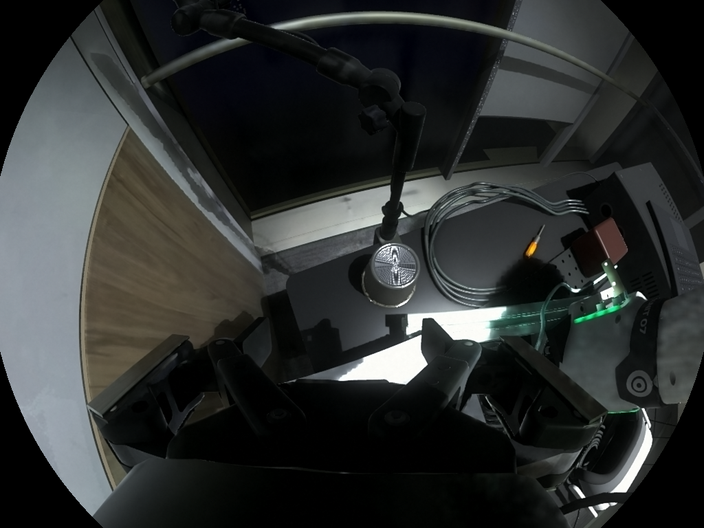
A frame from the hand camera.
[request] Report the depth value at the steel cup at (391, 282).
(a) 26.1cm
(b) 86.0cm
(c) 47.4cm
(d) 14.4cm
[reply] (a)
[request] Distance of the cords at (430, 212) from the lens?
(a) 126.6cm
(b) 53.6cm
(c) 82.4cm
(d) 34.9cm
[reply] (d)
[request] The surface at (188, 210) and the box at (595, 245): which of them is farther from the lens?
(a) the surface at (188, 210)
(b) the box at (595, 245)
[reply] (a)
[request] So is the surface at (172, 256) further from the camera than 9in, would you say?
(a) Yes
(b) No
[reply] (a)
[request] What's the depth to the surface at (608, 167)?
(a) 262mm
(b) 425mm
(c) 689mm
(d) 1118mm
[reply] (b)
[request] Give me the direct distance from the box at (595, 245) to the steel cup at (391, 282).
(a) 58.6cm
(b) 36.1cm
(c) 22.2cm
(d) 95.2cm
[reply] (b)
